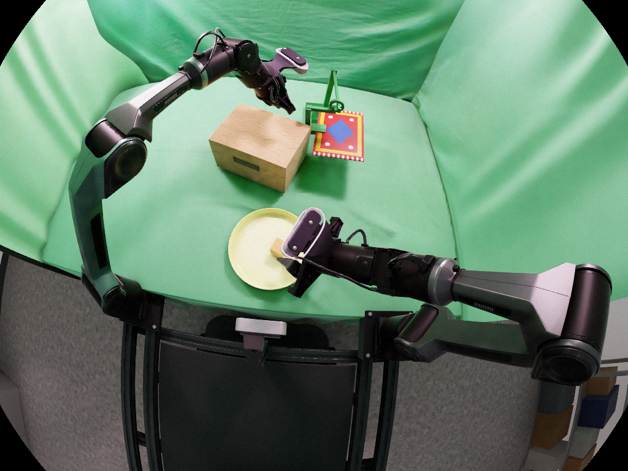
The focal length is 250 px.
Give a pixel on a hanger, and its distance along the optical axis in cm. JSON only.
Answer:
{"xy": [314, 130], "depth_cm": 56.2}

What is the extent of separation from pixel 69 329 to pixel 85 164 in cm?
162.6

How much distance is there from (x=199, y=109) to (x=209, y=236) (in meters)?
0.44

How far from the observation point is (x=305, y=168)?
24.54 inches

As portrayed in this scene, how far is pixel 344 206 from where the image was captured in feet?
1.97

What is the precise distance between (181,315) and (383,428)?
3.591ft

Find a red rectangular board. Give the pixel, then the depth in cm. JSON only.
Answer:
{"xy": [349, 130], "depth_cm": 57.6}

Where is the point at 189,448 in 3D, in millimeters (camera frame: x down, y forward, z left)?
(539, 400, 315)

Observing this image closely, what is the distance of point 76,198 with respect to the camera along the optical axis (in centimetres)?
21.0

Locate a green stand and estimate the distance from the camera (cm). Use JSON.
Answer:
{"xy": [332, 78], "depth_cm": 55.4}

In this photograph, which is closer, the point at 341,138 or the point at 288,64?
the point at 288,64

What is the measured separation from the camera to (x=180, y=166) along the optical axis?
0.58 meters

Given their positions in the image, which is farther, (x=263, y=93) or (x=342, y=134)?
(x=342, y=134)

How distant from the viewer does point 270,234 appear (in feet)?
1.81

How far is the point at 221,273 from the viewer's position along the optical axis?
509mm

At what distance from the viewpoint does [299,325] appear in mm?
1016

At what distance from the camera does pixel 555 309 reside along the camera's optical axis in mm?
122

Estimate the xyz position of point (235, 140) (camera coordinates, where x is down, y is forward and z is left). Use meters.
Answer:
(-0.210, 0.500, 0.174)

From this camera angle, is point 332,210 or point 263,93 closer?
point 263,93

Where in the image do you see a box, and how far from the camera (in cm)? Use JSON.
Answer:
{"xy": [264, 159], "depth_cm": 49.2}

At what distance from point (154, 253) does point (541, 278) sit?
0.68m
